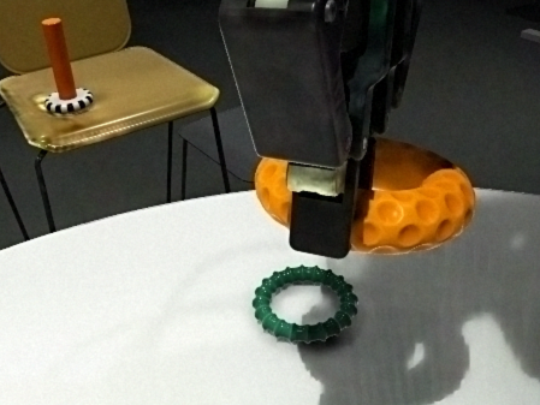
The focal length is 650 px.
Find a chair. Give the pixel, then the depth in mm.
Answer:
(146,95), 1465 mm

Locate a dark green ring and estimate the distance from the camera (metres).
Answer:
(340, 290), 0.404 metres

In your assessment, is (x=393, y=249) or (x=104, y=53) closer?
(x=393, y=249)

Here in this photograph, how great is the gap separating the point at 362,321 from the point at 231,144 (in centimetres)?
154.6

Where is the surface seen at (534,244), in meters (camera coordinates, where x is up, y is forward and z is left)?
(-0.028, 0.449, -0.176)

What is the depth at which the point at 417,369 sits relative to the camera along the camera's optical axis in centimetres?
36.3

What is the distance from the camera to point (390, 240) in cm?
23.2

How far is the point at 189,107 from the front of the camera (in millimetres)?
1443

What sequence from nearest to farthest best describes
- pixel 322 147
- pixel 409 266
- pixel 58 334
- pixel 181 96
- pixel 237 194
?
pixel 322 147
pixel 58 334
pixel 409 266
pixel 237 194
pixel 181 96

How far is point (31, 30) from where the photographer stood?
1.59 meters

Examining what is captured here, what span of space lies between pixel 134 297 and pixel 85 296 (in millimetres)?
33

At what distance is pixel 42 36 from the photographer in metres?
1.61

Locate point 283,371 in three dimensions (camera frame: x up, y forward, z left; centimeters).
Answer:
(-9.4, 36.5, -0.7)

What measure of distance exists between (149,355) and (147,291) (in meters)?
0.06

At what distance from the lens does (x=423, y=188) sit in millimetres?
246

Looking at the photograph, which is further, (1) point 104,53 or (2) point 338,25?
(1) point 104,53

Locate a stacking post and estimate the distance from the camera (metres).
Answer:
(61, 70), 1.368 metres

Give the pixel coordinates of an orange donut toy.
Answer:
(389, 221)

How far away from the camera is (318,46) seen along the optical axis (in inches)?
6.21

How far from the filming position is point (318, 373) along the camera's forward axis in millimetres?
364

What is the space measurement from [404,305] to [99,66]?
139.0cm
